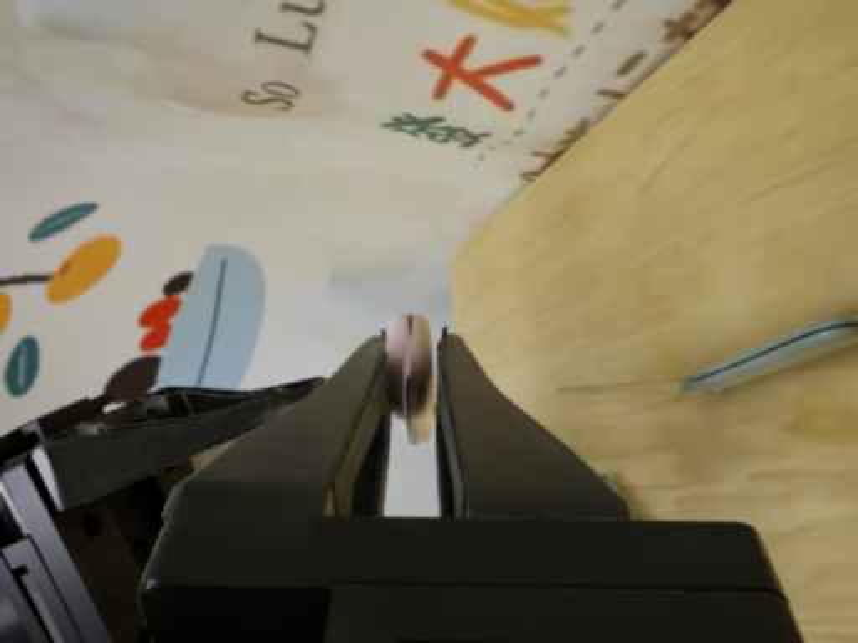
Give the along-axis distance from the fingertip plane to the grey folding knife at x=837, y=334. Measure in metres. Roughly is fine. 0.09 m
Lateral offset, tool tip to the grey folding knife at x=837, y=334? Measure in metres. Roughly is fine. Right: 0.14 m
